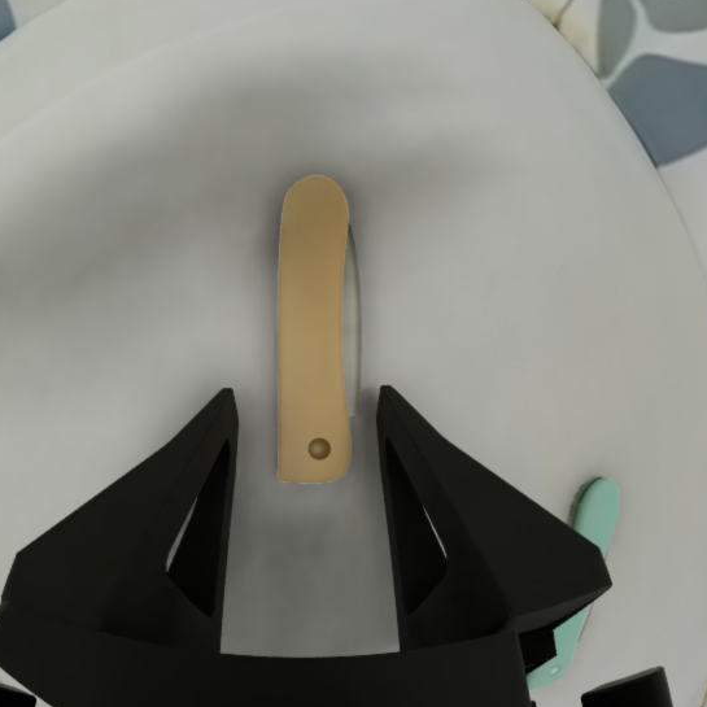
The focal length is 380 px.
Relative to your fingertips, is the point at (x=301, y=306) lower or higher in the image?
higher

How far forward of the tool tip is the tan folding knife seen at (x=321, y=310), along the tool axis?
1.9 cm

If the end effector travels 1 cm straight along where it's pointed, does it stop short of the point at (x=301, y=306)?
yes

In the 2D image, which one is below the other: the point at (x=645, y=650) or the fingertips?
the point at (x=645, y=650)

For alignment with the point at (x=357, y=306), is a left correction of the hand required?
no

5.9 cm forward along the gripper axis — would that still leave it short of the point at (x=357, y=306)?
no

